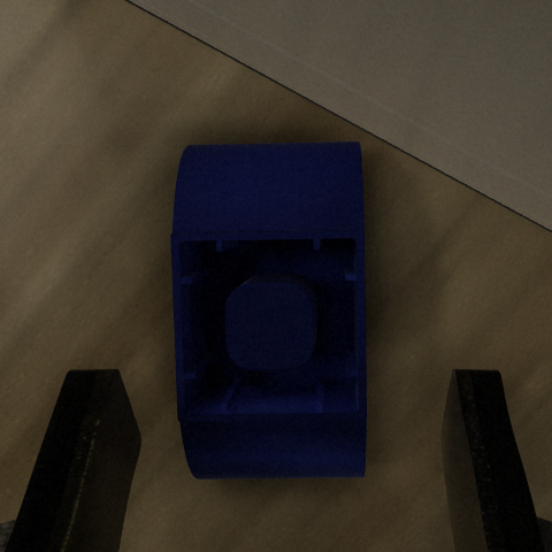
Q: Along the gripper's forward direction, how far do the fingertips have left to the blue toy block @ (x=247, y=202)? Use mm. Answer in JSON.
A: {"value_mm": 18}
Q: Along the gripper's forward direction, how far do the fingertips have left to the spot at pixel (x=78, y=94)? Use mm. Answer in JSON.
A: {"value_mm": 48}
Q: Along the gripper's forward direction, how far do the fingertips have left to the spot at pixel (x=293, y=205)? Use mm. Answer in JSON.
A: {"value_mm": 17}
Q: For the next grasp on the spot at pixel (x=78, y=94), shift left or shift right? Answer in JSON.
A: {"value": "left"}
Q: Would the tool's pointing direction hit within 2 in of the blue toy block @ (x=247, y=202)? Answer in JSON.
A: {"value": true}
